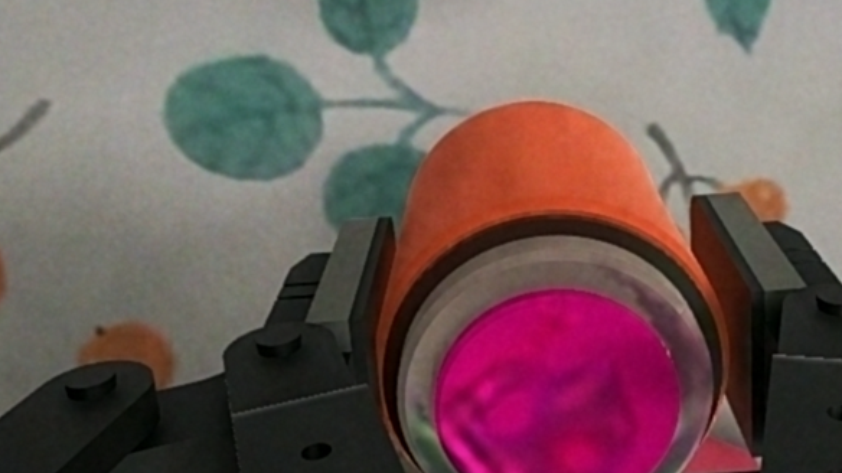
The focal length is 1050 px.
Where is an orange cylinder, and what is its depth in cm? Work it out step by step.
Pixel: (561, 263)
Opposite edges: (385, 299), (717, 299)
Size in pixels = 717 - 385 = 332 px
True size ≈ 4.1 cm
Depth = focal length × true size / size in pixels = 1050 × 4.1 / 332 = 13.0 cm
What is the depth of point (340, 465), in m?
0.083
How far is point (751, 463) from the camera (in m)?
0.272
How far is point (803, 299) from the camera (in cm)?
11.7
